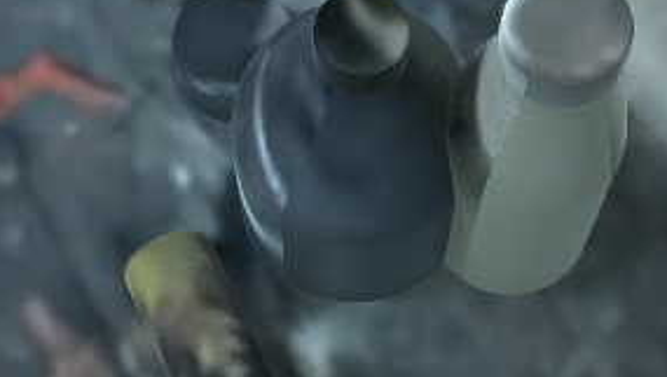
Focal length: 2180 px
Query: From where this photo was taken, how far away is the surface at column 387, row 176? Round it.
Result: 0.56 meters
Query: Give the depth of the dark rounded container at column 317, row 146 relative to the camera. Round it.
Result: 0.56 meters
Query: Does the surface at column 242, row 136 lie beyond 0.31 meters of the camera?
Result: yes
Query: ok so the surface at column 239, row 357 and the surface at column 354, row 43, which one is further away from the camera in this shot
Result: the surface at column 239, row 357
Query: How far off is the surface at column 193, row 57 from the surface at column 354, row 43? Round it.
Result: 0.14 meters
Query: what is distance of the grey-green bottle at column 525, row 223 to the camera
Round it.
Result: 0.57 meters
